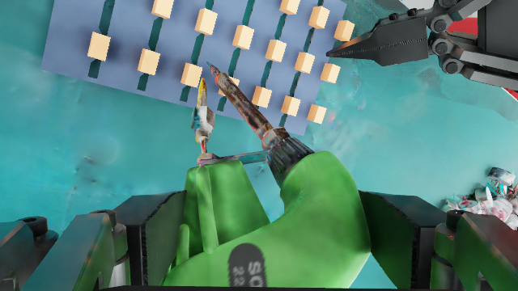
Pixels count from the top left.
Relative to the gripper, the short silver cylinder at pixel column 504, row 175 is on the right.
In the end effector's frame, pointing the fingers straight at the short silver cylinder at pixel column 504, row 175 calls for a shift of 27.9 centimeters right and 4.4 centimeters down.
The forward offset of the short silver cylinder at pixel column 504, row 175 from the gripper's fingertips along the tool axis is 23.6 centimeters.
